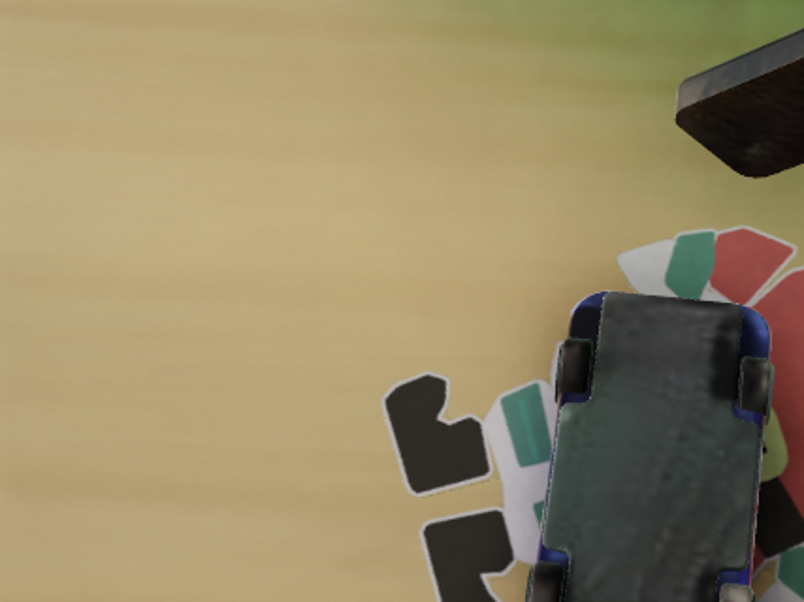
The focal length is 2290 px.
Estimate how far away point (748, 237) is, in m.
0.39
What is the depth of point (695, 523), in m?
0.34
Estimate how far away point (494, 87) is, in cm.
40.2
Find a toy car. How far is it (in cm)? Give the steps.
Position in the image: (667, 473)
Edge pixels: (544, 499), (756, 520)
Span in the image = √((756 − 544)² + (520 − 499)²) = 213 px
True span ≈ 3.2 cm
Distance from the camera = focal length × true span / span in the image = 2290 × 3.2 / 213 = 34.4 cm
